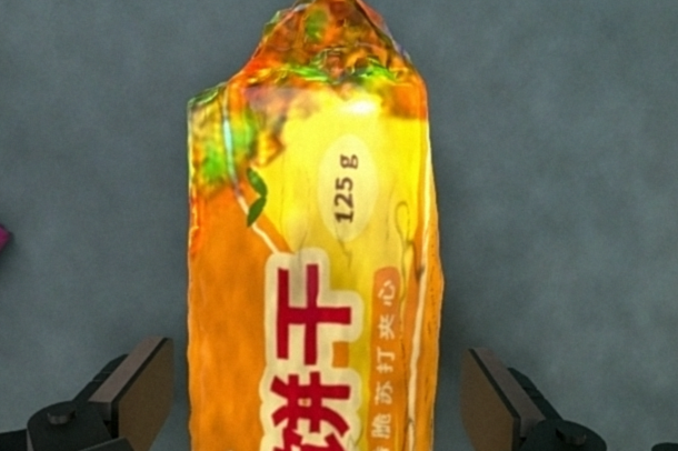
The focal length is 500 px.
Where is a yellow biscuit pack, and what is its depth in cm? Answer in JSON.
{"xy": [271, 372], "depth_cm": 10.6}
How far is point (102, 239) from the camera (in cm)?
16.3
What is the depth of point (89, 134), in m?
0.160
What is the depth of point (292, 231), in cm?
10.3
